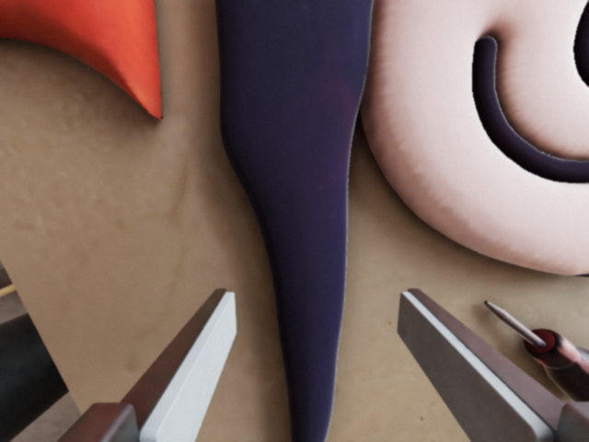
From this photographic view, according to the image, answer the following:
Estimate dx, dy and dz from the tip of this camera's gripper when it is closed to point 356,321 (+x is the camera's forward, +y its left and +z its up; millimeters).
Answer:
(65, -34, -34)

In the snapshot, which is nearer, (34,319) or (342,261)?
(342,261)

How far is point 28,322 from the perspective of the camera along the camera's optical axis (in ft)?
1.16

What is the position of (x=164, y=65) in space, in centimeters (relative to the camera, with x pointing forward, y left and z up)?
(13.5, 8.0, 9.5)

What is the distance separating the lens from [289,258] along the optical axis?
0.12 metres

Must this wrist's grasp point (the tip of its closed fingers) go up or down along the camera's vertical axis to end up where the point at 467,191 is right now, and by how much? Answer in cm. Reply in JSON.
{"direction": "up", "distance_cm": 5.1}

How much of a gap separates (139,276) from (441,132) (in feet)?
0.66

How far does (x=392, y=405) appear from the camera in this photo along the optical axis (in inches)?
6.17

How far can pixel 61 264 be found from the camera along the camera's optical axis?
14.8cm

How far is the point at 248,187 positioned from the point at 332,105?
0.06 m

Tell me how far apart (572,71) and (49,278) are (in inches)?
13.01

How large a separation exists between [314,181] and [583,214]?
14.5 centimetres

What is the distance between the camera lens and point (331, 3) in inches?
4.14

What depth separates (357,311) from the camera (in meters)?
0.15

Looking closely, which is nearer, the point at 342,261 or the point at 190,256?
the point at 342,261

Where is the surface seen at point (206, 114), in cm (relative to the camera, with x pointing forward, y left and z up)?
(13.8, 5.5, 6.6)

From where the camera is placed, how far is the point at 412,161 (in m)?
0.12

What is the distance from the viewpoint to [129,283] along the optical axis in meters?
0.15

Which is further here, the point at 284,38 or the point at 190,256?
the point at 190,256

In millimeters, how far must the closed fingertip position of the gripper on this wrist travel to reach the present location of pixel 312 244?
39

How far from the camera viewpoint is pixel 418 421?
0.16m

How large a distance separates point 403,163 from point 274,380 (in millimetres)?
165

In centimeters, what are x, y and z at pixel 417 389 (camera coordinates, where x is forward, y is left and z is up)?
(15.5, -8.6, -11.8)

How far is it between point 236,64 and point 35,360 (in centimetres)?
49.6

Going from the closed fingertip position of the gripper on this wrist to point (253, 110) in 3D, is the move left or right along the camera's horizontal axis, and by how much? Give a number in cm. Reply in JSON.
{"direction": "left", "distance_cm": 2.9}
